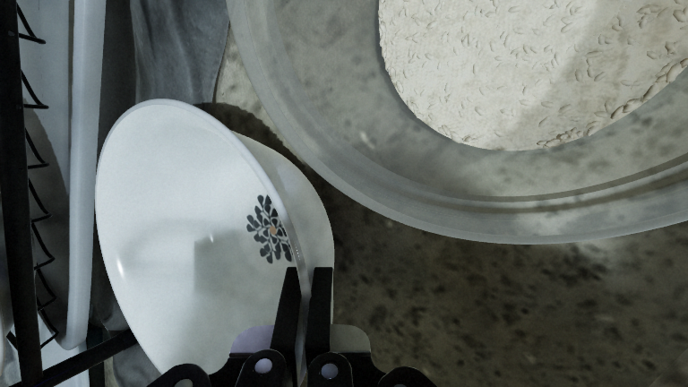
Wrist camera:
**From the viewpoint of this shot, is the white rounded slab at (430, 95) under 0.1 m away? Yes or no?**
no

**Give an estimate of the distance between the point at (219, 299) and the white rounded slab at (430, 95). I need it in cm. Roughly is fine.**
17

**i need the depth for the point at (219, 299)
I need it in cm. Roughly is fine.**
21

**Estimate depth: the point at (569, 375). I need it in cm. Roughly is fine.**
14

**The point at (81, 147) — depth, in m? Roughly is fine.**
0.21

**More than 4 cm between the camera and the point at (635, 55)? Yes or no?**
yes

